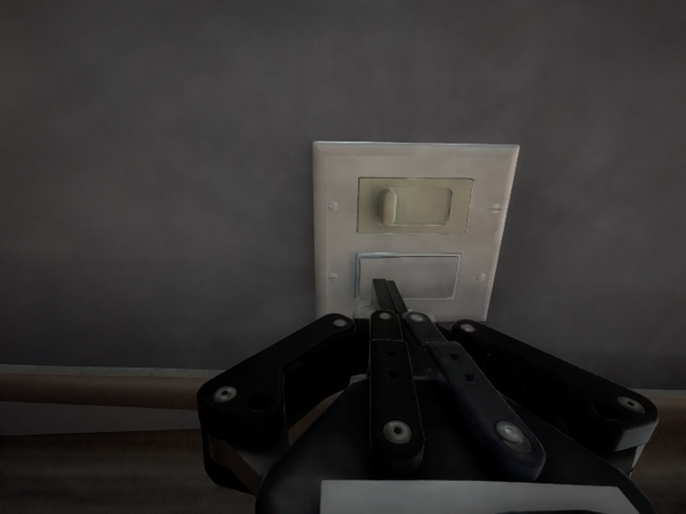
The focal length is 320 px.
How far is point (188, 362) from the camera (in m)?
0.228
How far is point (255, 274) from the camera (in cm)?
20.7
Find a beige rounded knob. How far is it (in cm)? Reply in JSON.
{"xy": [389, 194], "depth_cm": 17.9}
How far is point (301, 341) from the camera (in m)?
0.106
